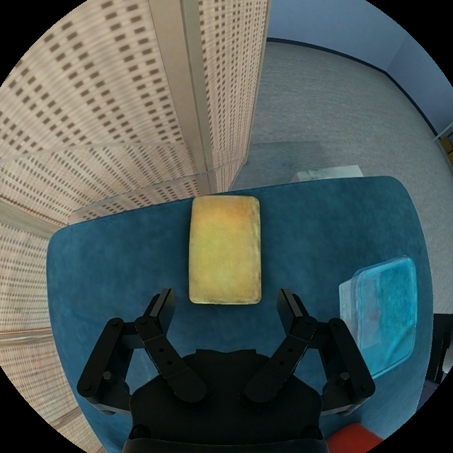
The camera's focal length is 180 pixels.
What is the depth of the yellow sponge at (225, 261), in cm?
17.8
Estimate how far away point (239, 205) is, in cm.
18.5
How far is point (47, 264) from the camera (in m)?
0.20
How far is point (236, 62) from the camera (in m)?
0.29
